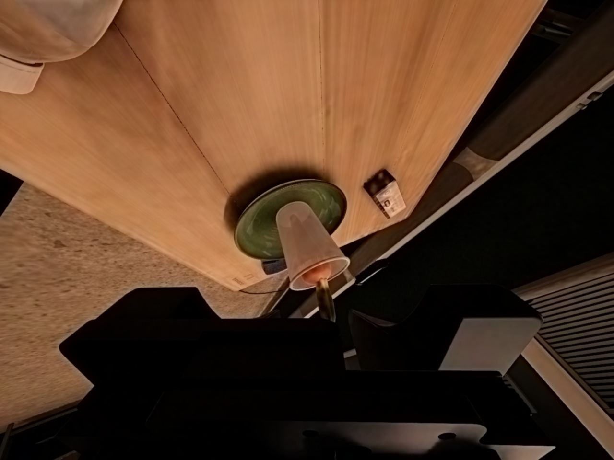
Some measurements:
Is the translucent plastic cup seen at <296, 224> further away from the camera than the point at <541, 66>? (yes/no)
No.
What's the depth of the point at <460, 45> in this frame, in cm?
21.9
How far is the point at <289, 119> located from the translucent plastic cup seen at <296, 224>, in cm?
13.5
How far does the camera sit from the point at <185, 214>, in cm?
25.6
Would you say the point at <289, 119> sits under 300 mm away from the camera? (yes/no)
Yes.
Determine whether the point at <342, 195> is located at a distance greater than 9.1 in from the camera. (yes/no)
Yes.
